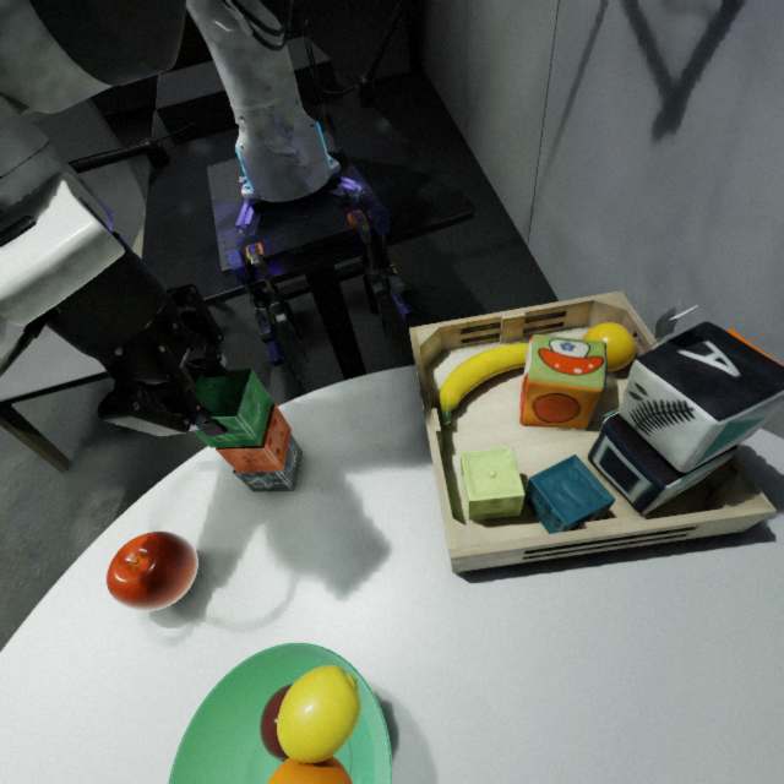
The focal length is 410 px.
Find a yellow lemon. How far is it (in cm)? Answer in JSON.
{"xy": [317, 727], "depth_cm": 27.4}
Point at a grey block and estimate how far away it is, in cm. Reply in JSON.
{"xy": [286, 480], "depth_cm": 46.1}
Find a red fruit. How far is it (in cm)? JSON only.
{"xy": [143, 571], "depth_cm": 37.7}
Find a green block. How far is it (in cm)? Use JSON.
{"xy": [243, 408], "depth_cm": 36.9}
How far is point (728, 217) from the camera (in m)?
0.778
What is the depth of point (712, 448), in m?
0.317
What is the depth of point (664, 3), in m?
0.838
